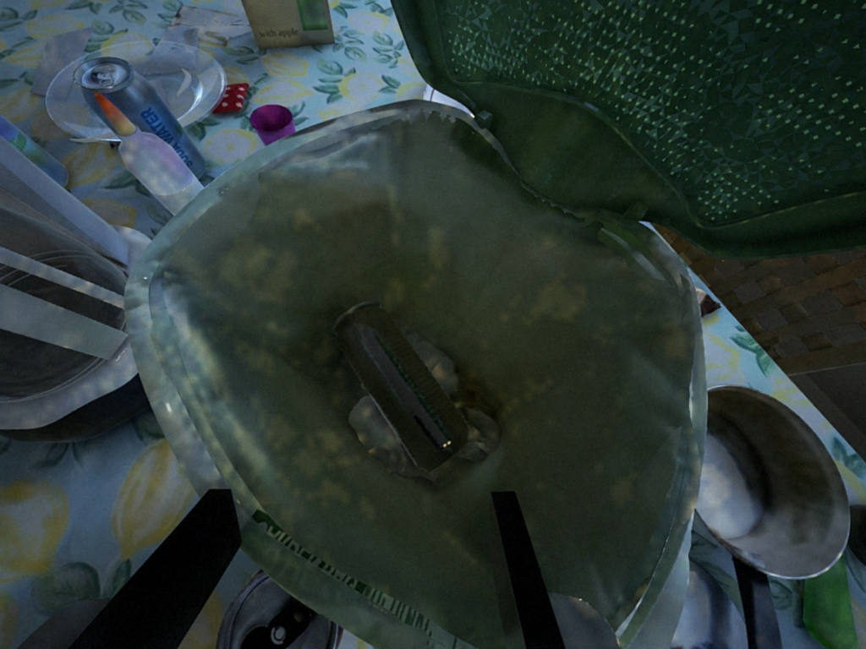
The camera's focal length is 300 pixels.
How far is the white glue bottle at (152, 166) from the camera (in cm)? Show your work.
Actual span: about 5.0 cm
Edge pixels: (138, 180), (172, 147)
Apparent span = sqrt((172 - 138)^2 + (180 - 147)^2) = 47 px
Depth = focal length * actual span / apparent span = 300 * 5.0 / 47 = 31.9 cm
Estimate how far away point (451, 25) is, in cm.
14.9
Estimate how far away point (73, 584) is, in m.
0.259
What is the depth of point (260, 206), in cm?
17.1
